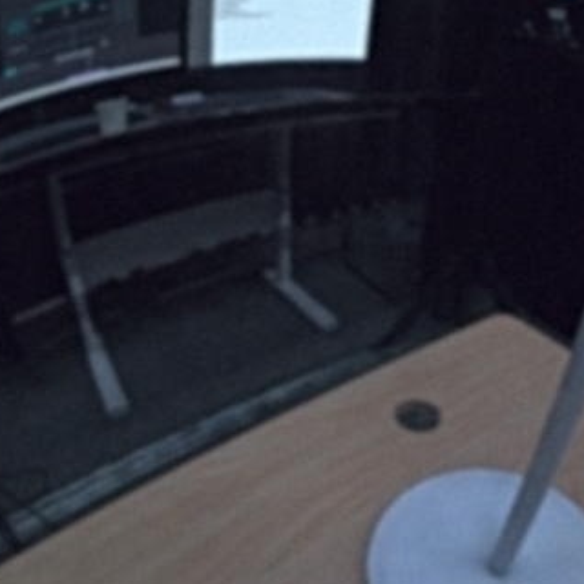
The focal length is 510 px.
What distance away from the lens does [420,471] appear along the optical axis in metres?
0.435

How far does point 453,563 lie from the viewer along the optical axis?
33.5 cm

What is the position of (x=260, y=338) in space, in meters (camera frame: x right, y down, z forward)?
(-0.107, 0.153, 1.725)

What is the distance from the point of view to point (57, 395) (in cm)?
154.8

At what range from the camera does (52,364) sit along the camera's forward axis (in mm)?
1700

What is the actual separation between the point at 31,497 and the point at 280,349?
0.888 meters

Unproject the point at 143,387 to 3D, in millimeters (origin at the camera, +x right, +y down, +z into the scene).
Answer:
(-470, 271, 1542)

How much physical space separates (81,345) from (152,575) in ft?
5.121

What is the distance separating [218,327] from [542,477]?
62.79 inches

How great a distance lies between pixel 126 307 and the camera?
6.447ft

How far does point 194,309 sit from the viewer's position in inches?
75.74

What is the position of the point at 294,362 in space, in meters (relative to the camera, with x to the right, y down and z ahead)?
(0.008, 0.218, 1.599)

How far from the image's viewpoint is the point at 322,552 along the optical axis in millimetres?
370

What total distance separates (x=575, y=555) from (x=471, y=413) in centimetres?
19.7

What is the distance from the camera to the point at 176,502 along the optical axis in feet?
1.398

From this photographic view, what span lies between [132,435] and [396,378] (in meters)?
1.032

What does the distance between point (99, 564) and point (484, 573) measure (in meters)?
0.321

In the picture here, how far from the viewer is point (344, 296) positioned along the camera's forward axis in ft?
6.373
